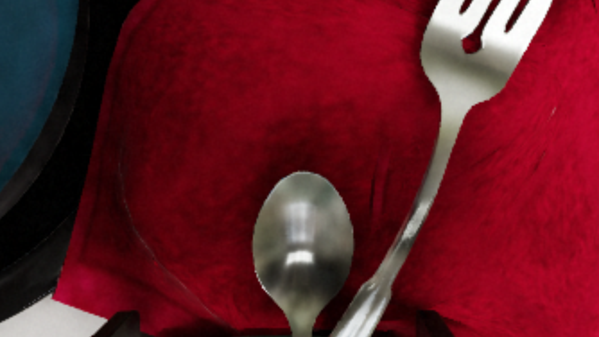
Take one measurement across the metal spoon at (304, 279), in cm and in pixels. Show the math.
Real size ≈ 2.7 cm
Edges: (258, 279), (345, 279)
Apparent size = 345 − 258 = 87 px
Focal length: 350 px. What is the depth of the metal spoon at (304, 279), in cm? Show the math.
Distance from the camera = focal length × real size ÷ apparent size = 350 × 2.7 ÷ 87 = 10.9 cm
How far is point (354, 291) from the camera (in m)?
0.121
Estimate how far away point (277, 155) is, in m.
0.104
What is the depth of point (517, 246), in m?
0.111
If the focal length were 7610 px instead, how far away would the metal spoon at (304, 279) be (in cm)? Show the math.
Distance from the camera = focal length × real size ÷ apparent size = 7610 × 2.7 ÷ 87 = 236.2 cm
